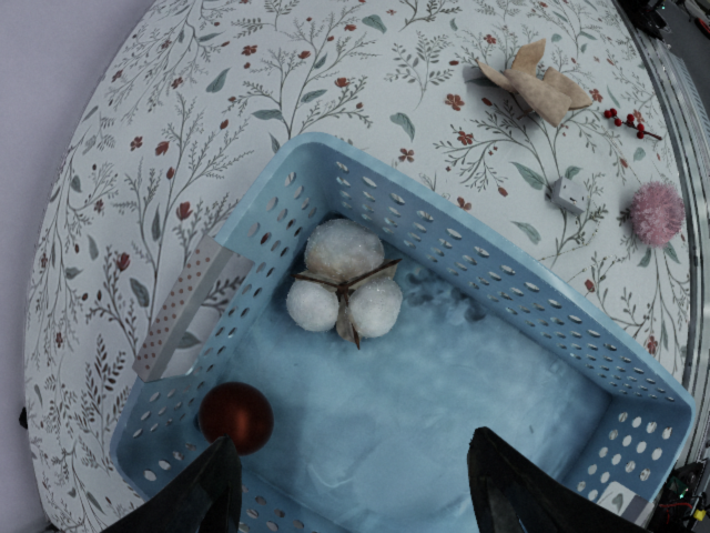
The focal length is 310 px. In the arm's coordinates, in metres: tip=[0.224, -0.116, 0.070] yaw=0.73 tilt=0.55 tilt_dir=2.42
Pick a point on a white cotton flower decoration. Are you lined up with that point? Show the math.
White cotton flower decoration: pixel (346, 273)
Going straight down, the gripper lands at: (364, 384)
Offset right in the image ~ -0.007 m
Offset up in the image ~ 0.068 m
Image right, in the arm's axes = (cos(yaw), sin(yaw)) = (cos(0.73), sin(0.73)) = (0.745, 0.667)
Image up, in the arm's axes = (-sin(yaw), cos(yaw)) = (-0.667, 0.745)
Move = offset right * image right + offset up * image up = -0.007 * (0.745, 0.667) + 0.068 * (-0.667, 0.745) = (-0.051, 0.046) m
Goal = tip + move = (0.224, -0.116) + (-0.051, 0.046) = (0.173, -0.070) m
Distance to move = sqrt((-0.051)**2 + 0.046**2) = 0.069 m
Lined up (within 0.02 m)? 0.069 >= 0.02, so no
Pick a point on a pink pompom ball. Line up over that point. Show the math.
Pink pompom ball: pixel (651, 221)
Going straight down, the gripper lands at: (364, 384)
Offset right in the image ~ 0.236 m
Offset up in the image ~ 0.099 m
Image right, in the arm's axes = (cos(yaw), sin(yaw)) = (cos(0.73), sin(0.73)) = (0.745, 0.667)
Image up, in the arm's axes = (-sin(yaw), cos(yaw)) = (-0.667, 0.745)
Move = offset right * image right + offset up * image up = 0.236 * (0.745, 0.667) + 0.099 * (-0.667, 0.745) = (0.110, 0.231) m
Goal = tip + move = (0.224, -0.116) + (0.110, 0.231) = (0.334, 0.115) m
Distance to move = sqrt(0.110**2 + 0.231**2) = 0.256 m
Already lined up (within 0.02 m)? 0.256 >= 0.02, so no
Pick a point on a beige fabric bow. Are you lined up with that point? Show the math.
Beige fabric bow: pixel (553, 107)
Going straight down, the gripper lands at: (364, 384)
Offset right in the image ~ 0.144 m
Offset up in the image ~ 0.179 m
Image right, in the arm's axes = (cos(yaw), sin(yaw)) = (cos(0.73), sin(0.73)) = (0.745, 0.667)
Image up, in the arm's axes = (-sin(yaw), cos(yaw)) = (-0.667, 0.745)
Move = offset right * image right + offset up * image up = 0.144 * (0.745, 0.667) + 0.179 * (-0.667, 0.745) = (-0.012, 0.229) m
Goal = tip + move = (0.224, -0.116) + (-0.012, 0.229) = (0.212, 0.113) m
Distance to move = sqrt((-0.012)**2 + 0.229**2) = 0.229 m
Lined up (within 0.02 m)? 0.229 >= 0.02, so no
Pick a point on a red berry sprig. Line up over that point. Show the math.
Red berry sprig: pixel (614, 114)
Going straight down, the gripper lands at: (364, 384)
Offset right in the image ~ 0.256 m
Offset up in the image ~ 0.216 m
Image right, in the arm's axes = (cos(yaw), sin(yaw)) = (cos(0.73), sin(0.73)) = (0.745, 0.667)
Image up, in the arm's axes = (-sin(yaw), cos(yaw)) = (-0.667, 0.745)
Move = offset right * image right + offset up * image up = 0.256 * (0.745, 0.667) + 0.216 * (-0.667, 0.745) = (0.047, 0.332) m
Goal = tip + move = (0.224, -0.116) + (0.047, 0.332) = (0.271, 0.216) m
Distance to move = sqrt(0.047**2 + 0.332**2) = 0.335 m
Already lined up (within 0.02 m)? 0.335 >= 0.02, so no
